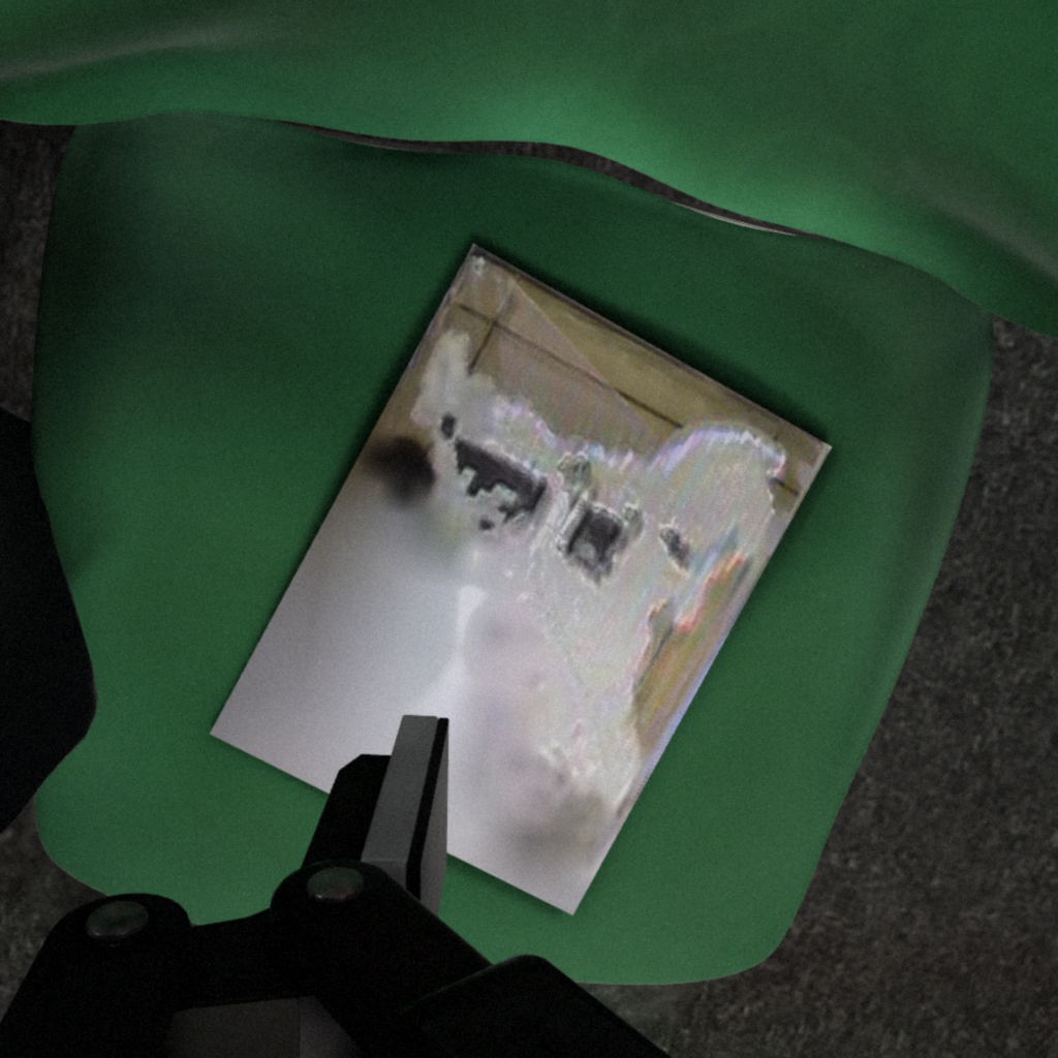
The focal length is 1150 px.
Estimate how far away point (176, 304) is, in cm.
58.1
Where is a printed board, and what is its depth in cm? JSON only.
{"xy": [591, 607], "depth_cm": 61.0}
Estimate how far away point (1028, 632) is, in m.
1.104
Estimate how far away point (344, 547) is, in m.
0.596
